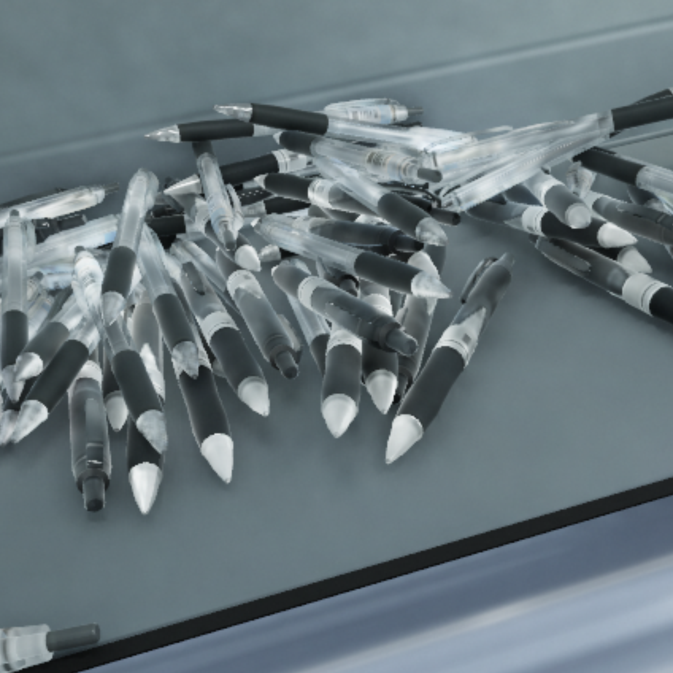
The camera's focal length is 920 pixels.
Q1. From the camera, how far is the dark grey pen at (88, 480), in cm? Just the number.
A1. 24.1

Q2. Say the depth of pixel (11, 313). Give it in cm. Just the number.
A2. 32.8

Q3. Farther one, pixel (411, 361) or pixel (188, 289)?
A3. pixel (188, 289)

